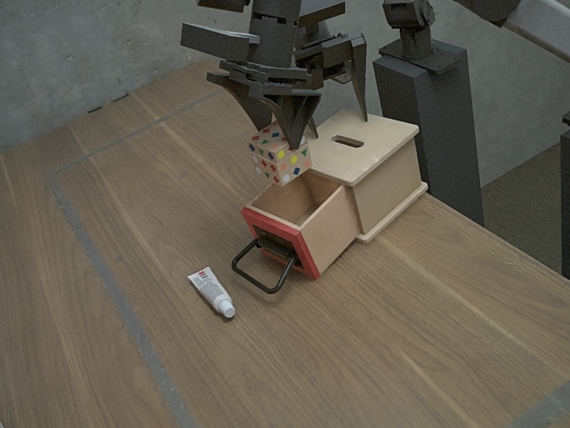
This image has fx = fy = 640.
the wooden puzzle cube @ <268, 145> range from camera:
81cm.
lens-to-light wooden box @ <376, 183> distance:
89cm.
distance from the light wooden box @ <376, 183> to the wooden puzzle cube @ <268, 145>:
17cm.
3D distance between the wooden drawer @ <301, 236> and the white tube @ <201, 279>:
18cm.
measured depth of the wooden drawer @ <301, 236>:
83cm.
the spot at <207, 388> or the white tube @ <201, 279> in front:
The spot at <207, 388>.
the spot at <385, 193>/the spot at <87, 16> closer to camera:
The spot at <385, 193>.
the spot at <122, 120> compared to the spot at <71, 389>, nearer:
The spot at <71, 389>.
